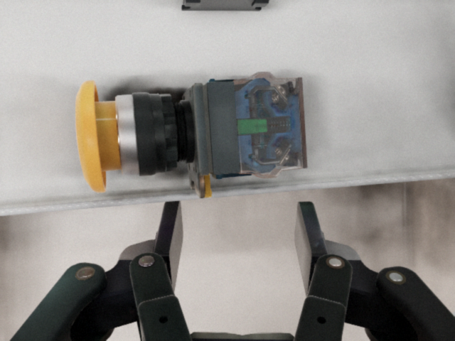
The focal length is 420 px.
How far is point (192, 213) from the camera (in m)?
0.244
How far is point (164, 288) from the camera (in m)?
0.131
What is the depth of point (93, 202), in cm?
15.8
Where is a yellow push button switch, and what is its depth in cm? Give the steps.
Position in the image: (134, 140)
Edges: (76, 142), (305, 131)
Span in the image = sqrt((305 - 76)**2 + (142 - 131)**2) = 229 px
Actual span ~ 7.7 cm
Distance = focal length * actual span / span in the image = 420 * 7.7 / 229 = 14.1 cm
